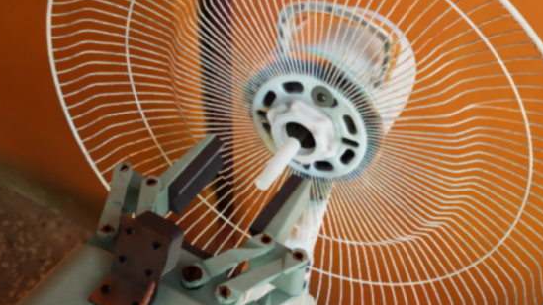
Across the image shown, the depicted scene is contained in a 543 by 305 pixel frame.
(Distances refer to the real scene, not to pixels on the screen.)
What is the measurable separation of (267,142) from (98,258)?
0.646ft

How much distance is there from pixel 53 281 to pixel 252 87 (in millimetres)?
210

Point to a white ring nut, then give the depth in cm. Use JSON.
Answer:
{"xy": [301, 115], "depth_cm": 52.5}

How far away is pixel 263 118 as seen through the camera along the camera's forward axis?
22.09 inches

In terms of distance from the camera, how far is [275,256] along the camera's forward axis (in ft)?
1.401

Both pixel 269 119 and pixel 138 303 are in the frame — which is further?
pixel 269 119

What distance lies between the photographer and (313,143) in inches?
21.33

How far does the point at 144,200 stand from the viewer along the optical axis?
441mm

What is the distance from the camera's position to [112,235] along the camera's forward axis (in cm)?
42.4

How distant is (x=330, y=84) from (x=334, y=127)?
3.2cm

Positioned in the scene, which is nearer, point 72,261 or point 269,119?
point 72,261

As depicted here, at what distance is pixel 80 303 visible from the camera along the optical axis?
15.19 inches

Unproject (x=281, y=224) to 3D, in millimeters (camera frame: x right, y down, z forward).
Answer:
(5, 40, 443)

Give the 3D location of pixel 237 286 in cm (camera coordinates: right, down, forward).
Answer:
(-1.7, 6.8, 40.6)

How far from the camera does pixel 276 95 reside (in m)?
0.542

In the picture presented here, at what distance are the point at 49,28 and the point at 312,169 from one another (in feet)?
0.683

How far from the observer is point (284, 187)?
46.4 cm

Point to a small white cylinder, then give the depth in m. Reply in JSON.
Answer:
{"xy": [290, 144], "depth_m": 0.526}

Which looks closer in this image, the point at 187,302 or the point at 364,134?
the point at 187,302
